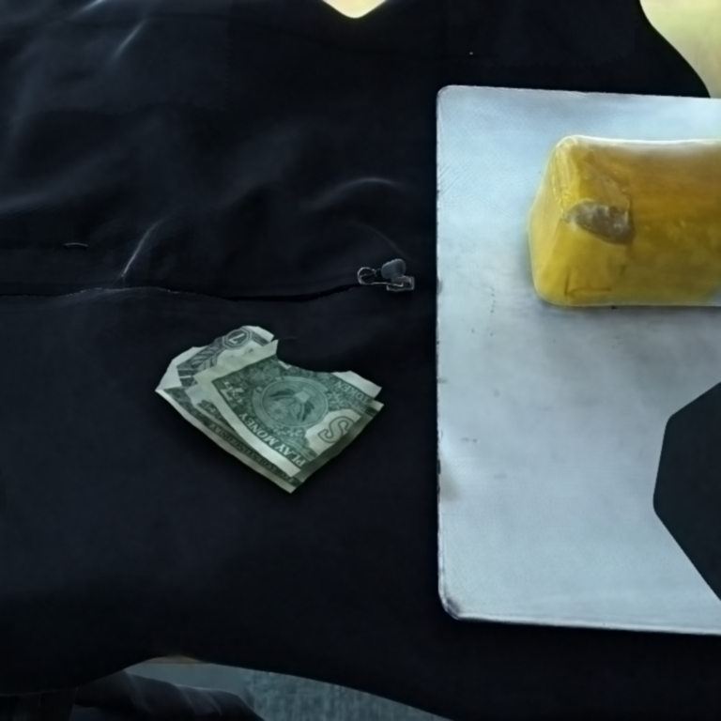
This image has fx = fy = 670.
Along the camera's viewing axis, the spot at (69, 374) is 0.311 metres out.
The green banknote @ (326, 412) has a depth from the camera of 0.294 metres.
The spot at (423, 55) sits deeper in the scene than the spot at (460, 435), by 0.111 metres.
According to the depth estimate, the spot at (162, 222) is 0.348 metres from the camera.
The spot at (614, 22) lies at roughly 0.396 metres from the camera.
